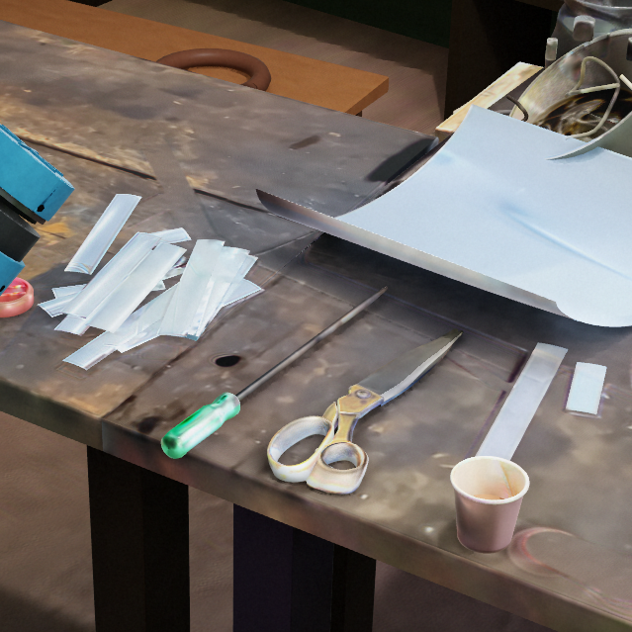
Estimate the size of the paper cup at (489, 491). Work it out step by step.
Actual span ≈ 6.3 cm
Endpoints: (489, 456), (489, 553)
Apparent span = 553 − 456 = 97 px
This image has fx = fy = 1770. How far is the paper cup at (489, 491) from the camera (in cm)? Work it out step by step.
Distance from the camera = focal length × actual span / apparent span = 1770 × 6.3 / 97 = 115.0 cm
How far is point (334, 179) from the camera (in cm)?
159.8
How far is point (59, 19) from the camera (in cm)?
312.3
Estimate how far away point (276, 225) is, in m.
1.518
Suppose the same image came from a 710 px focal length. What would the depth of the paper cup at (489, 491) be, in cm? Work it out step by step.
Distance from the camera = focal length × actual span / apparent span = 710 × 6.3 / 97 = 46.1 cm
